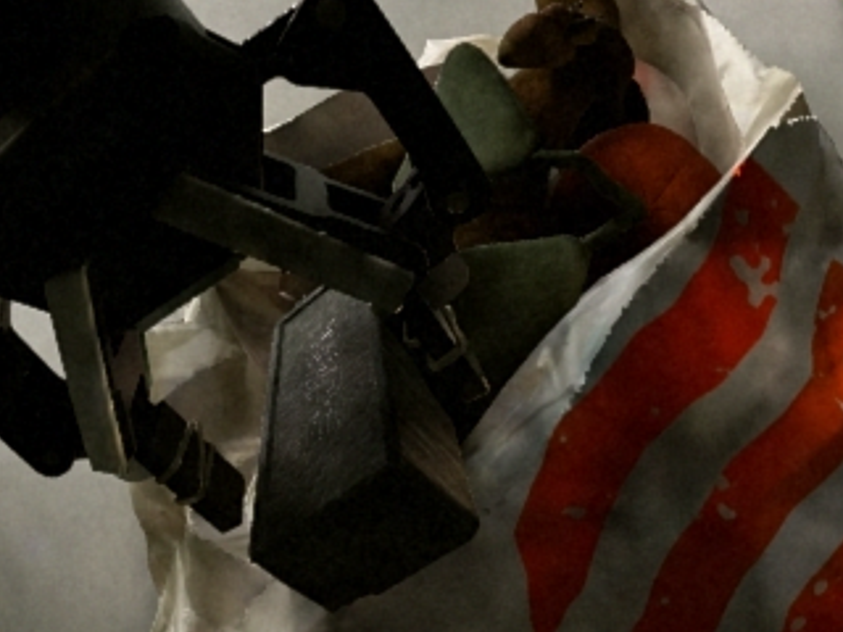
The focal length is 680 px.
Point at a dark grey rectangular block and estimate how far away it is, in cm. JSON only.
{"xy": [359, 438], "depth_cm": 16.2}
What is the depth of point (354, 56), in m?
0.128
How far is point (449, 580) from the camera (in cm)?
15.6
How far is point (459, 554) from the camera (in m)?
0.155
